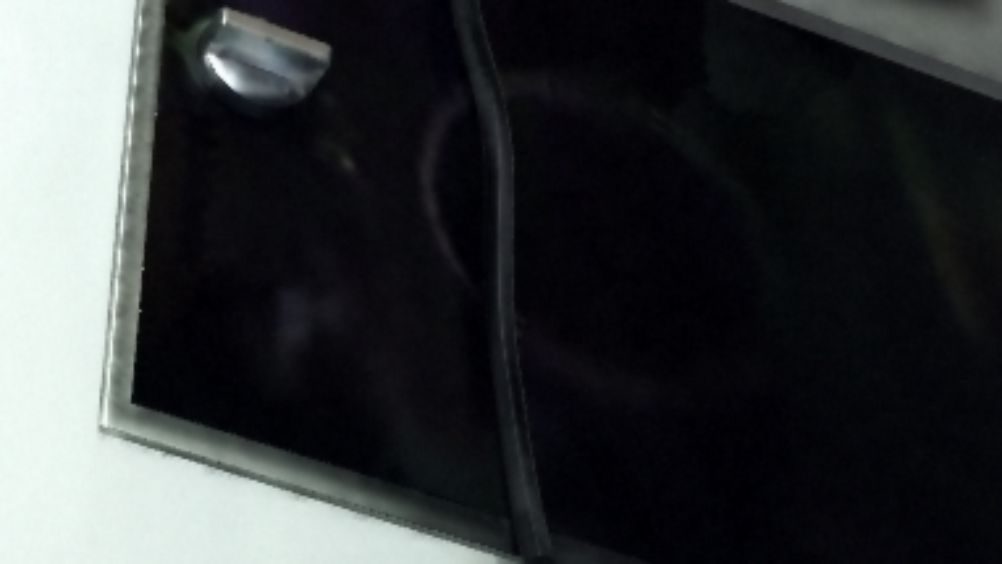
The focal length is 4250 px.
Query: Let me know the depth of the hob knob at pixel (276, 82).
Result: Around 1.47 meters
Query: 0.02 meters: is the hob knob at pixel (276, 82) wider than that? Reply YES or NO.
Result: YES
